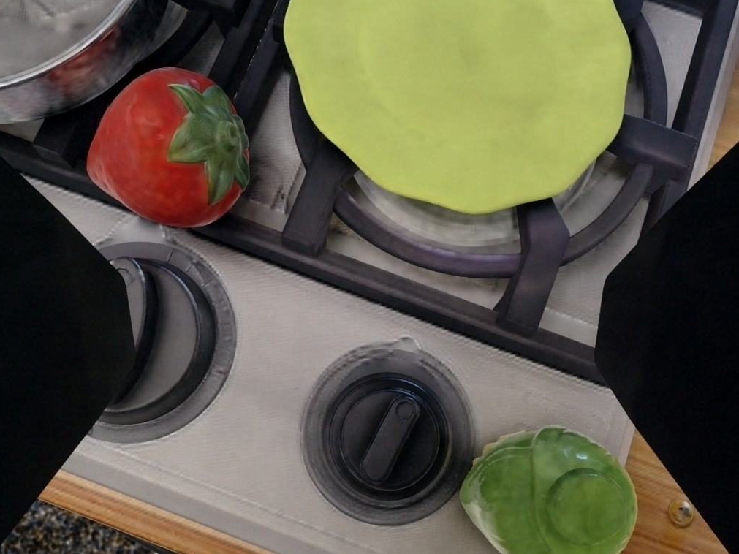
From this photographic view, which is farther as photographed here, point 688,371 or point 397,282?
point 397,282

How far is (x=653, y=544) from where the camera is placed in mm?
200

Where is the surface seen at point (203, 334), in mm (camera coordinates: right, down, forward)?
(-46, 16, 188)

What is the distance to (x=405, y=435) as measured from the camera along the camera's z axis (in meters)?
0.17

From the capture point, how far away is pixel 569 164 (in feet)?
0.61

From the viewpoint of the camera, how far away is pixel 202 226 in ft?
0.65

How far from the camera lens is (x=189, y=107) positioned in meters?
0.17

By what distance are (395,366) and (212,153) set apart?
7.8 centimetres

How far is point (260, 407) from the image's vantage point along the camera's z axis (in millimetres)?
194

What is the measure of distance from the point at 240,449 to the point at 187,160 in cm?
8.3

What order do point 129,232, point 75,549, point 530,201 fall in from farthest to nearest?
point 75,549 → point 129,232 → point 530,201

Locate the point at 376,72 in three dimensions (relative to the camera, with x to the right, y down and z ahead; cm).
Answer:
(0.2, -5.7, 18.8)

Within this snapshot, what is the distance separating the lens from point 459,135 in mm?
188

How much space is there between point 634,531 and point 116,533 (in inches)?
24.76

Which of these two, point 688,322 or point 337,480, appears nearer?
point 688,322

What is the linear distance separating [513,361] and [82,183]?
136 millimetres

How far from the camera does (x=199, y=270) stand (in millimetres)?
200

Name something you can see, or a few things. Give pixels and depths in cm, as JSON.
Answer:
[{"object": "stove knob", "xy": [383, 453], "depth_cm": 17.1}, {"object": "red strawberry", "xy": [186, 160], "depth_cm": 16.3}]
